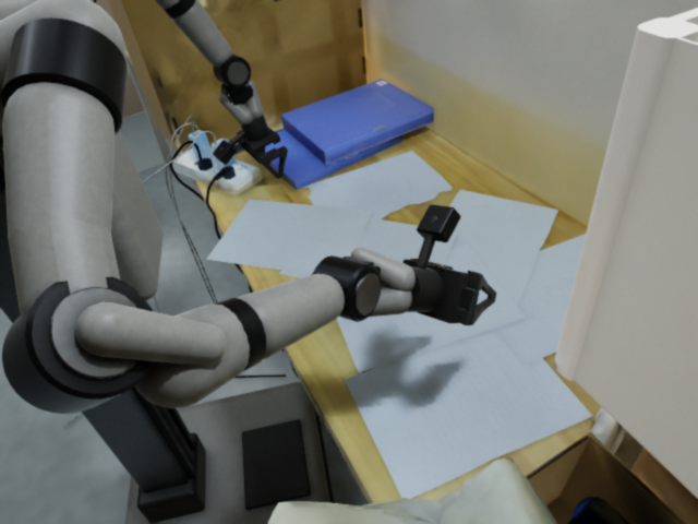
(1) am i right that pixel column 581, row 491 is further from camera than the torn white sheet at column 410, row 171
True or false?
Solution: False
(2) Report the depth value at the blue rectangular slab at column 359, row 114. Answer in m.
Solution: ~1.37 m
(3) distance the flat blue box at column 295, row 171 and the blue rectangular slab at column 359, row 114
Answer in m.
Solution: ~0.24 m
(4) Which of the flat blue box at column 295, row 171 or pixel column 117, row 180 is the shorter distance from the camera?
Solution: Pixel column 117, row 180
